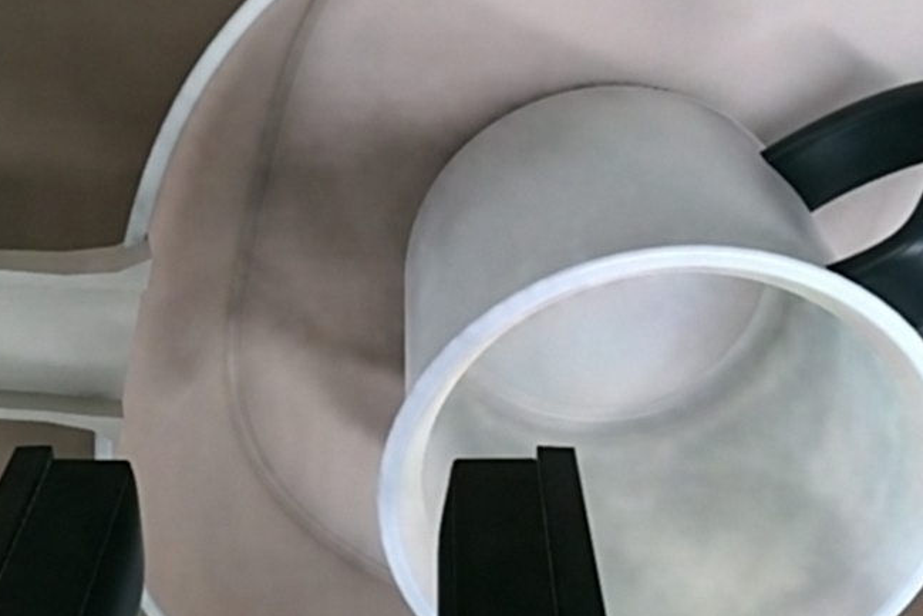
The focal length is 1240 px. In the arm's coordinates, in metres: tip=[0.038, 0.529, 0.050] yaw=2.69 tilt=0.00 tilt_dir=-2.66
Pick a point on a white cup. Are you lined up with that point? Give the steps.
White cup: at (733, 407)
Where the gripper would land: (344, 156)
Error right in the picture ≈ 0.086 m
Error up in the picture ≈ -0.056 m
Picture right, in the arm's axes = (cos(yaw), sin(yaw)) = (cos(2.69), sin(2.69)) = (-0.900, 0.436)
Picture up, in the arm's axes = (-sin(yaw), cos(yaw)) = (-0.436, -0.900)
Move = error right × picture right + error up × picture up = 0.086 × (-0.900, 0.436) + (-0.056) × (-0.436, -0.900) = (-0.053, 0.088) m
Goal = tip + move = (0.038, 0.529) + (-0.053, 0.088) = (-0.015, 0.617) m
Distance to move = √((-0.053)² + 0.088²) = 0.103 m
Lined up (within 0.02 m)? 0.103 ≥ 0.02, so no
